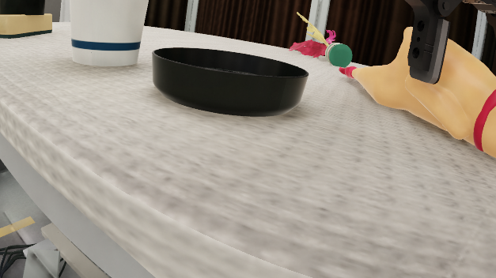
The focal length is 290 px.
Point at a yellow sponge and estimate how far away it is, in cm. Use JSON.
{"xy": [10, 26], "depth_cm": 27.9}
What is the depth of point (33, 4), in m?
0.311
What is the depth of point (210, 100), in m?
0.116
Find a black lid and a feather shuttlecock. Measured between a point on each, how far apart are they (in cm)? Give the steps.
Black lid: pixel (239, 91), depth ≈ 11.4 cm
Feather shuttlecock: pixel (339, 55), depth ≈ 43.0 cm
Gap in the image plane ≈ 17.5 cm
Depth gap = 43.0 − 11.4 = 31.6 cm
Total distance = √(gap in the image plane² + depth gap²) = √(17.5² + 31.6²) = 36.1 cm
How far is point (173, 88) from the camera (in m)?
0.121
